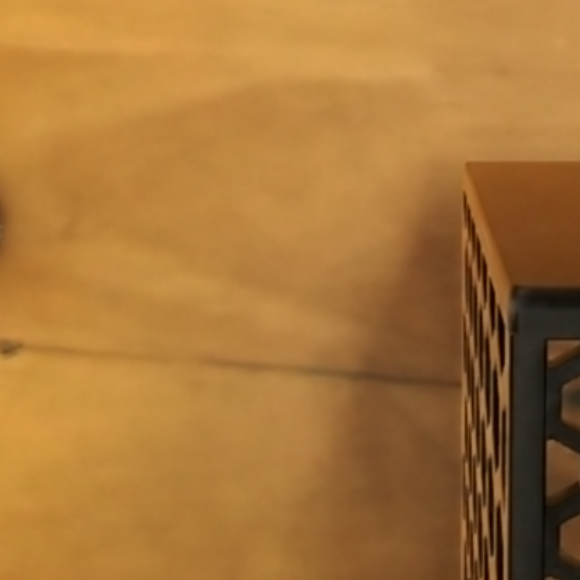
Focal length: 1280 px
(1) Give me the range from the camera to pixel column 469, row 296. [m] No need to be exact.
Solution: 0.24
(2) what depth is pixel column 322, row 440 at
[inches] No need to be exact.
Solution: 13
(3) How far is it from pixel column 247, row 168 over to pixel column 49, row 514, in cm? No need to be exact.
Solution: 10
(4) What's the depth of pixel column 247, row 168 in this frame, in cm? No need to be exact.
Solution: 32
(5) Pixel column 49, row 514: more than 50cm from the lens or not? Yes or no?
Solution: no
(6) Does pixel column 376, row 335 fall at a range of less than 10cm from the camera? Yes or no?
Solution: no
